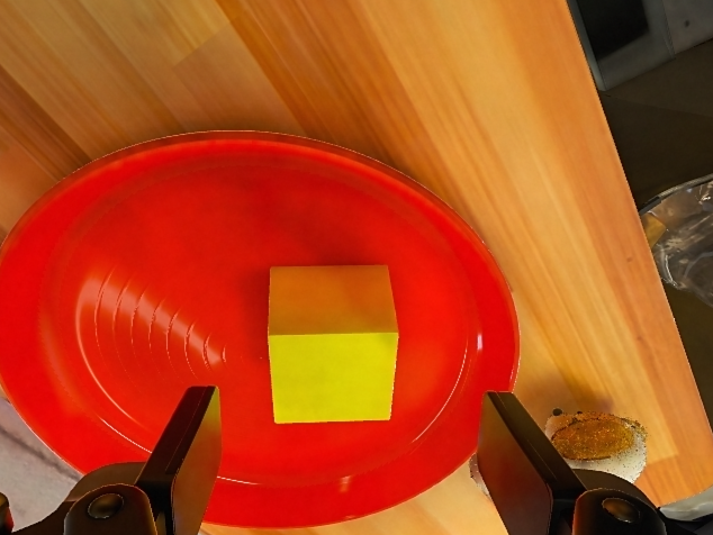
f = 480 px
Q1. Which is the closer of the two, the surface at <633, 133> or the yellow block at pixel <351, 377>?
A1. yellow block at pixel <351, 377>

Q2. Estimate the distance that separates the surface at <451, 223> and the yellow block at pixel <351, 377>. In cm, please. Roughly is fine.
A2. 6

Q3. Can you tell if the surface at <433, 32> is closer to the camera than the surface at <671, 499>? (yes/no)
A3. yes

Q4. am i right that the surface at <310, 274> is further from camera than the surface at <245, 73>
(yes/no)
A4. yes

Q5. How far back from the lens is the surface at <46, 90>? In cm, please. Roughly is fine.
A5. 13

